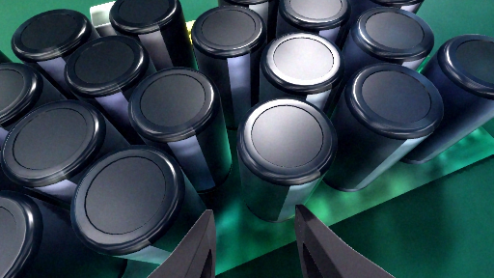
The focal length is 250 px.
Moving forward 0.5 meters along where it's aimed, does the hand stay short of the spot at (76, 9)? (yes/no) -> No.
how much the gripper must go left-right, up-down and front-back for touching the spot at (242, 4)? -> 0.003 meters left / 0.079 meters up / 0.064 meters forward.
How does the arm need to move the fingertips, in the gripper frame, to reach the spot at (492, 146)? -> 0.148 meters right / 0.003 meters up / 0.051 meters forward.
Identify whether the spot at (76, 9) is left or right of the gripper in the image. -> Left.
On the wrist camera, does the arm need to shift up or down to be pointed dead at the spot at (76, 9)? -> Up.
